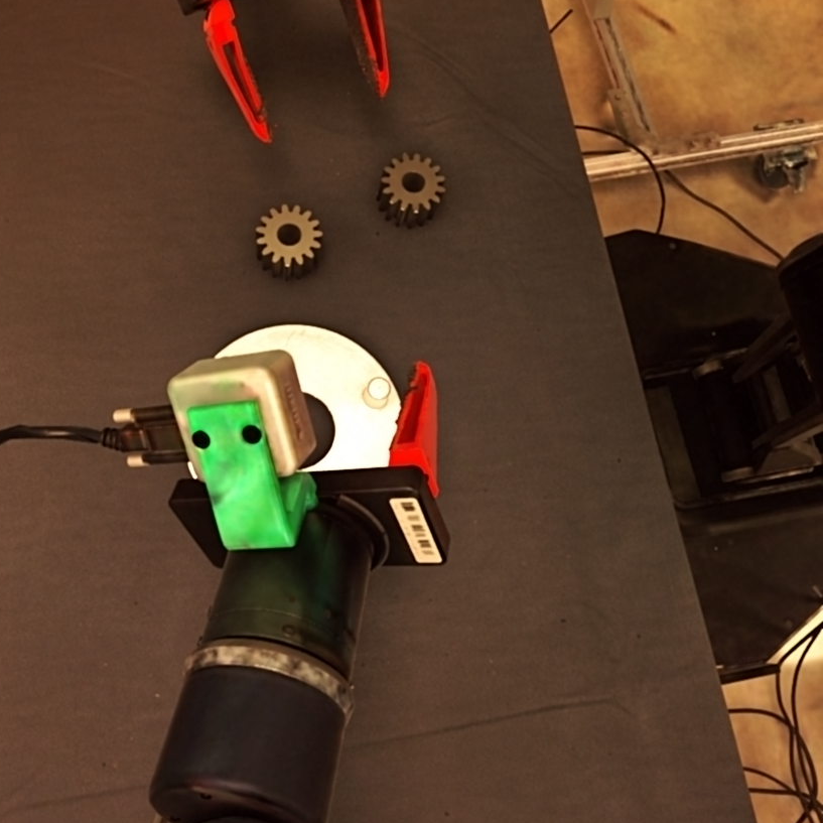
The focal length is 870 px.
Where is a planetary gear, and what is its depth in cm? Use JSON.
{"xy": [388, 197], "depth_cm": 56.5}
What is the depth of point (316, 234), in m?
0.548
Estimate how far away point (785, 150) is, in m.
1.534
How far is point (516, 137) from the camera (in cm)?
60.2
